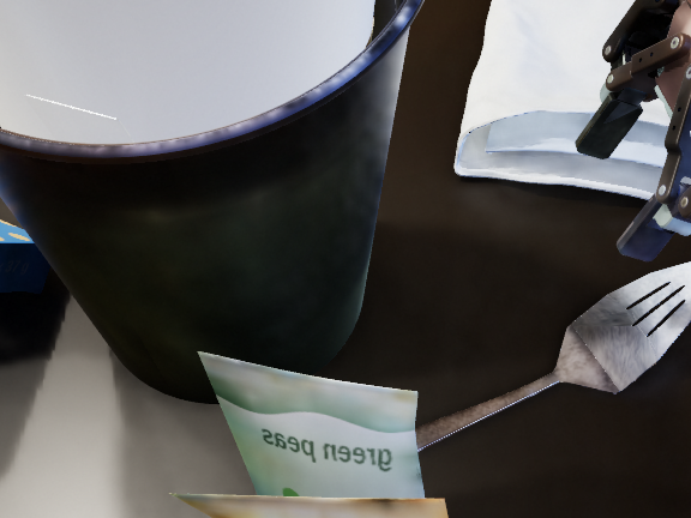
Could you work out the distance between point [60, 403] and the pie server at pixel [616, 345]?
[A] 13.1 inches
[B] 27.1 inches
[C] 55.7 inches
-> A
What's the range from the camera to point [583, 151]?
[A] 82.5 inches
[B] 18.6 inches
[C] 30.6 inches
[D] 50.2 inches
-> C
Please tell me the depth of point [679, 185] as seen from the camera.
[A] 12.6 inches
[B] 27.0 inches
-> B
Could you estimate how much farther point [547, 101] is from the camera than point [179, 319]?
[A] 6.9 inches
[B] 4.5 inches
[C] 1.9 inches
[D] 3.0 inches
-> A
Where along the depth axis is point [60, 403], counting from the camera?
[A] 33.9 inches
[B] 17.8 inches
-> A
